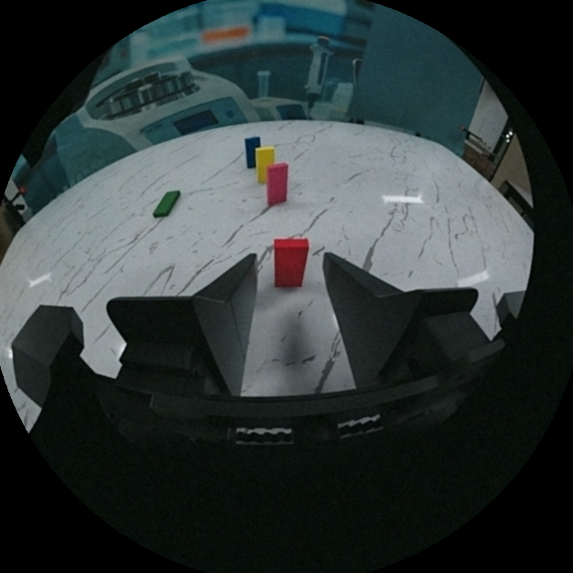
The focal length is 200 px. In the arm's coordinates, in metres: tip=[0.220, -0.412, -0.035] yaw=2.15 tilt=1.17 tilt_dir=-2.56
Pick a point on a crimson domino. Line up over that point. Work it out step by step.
Crimson domino: at (275, 183)
Spot straight below the gripper: (287, 293)
Gap right in the picture ≈ -0.008 m
Gap up in the picture ≈ 0.103 m
Picture right, in the arm's axes = (cos(yaw), sin(yaw)) = (cos(2.15), sin(2.15)) = (-0.547, 0.837)
Picture up, in the arm's axes = (-sin(yaw), cos(yaw)) = (-0.837, -0.547)
Move = gap right × picture right + gap up × picture up = -0.008 × (-0.547, 0.837) + 0.103 × (-0.837, -0.547) = (-0.082, -0.063) m
Goal = tip + move = (0.220, -0.412) + (-0.082, -0.063) = (0.138, -0.475) m
Length of the move = √((-0.082)² + (-0.063)²) = 0.103 m
Lined up before moving (within 0.02 m)? 0.103 ≥ 0.02, so no
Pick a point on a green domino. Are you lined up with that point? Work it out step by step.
Green domino: at (160, 210)
Spot straight below the gripper: (287, 293)
Gap right in the picture ≈ -0.135 m
Gap up in the picture ≈ 0.102 m
Picture right, in the arm's axes = (cos(yaw), sin(yaw)) = (cos(2.15), sin(2.15)) = (-0.547, 0.837)
Picture up, in the arm's axes = (-sin(yaw), cos(yaw)) = (-0.837, -0.547)
Move = gap right × picture right + gap up × picture up = -0.135 × (-0.547, 0.837) + 0.102 × (-0.837, -0.547) = (-0.012, -0.169) m
Goal = tip + move = (0.220, -0.412) + (-0.012, -0.169) = (0.208, -0.581) m
Length of the move = √((-0.012)² + (-0.169)²) = 0.169 m
Lined up (within 0.02 m)? 0.169 ≥ 0.02, so no
